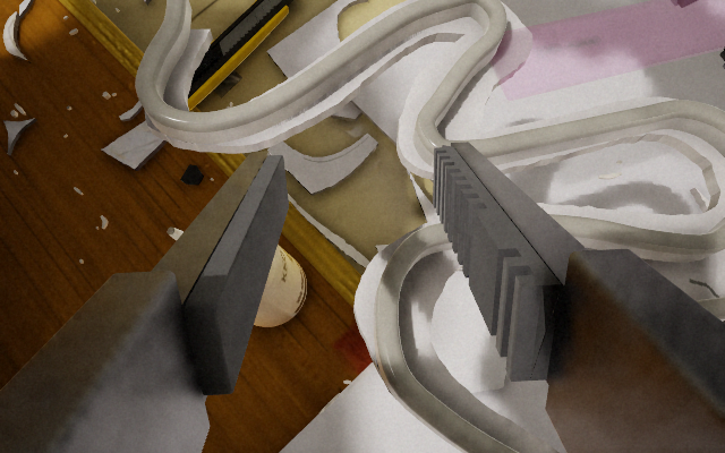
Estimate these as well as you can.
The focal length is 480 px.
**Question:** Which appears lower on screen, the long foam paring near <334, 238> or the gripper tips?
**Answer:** The long foam paring near <334, 238>.

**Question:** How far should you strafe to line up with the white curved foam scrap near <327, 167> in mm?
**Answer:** Left by 19 millimetres.

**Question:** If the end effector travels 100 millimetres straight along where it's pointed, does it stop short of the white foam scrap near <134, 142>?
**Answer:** Yes.

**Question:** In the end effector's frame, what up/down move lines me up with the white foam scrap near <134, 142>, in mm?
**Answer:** Down by 63 millimetres.

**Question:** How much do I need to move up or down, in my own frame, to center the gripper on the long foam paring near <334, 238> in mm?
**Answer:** Down by 117 millimetres.

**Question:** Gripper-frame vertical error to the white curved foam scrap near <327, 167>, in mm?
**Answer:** Down by 75 millimetres.

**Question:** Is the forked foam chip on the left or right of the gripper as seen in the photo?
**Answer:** Left.

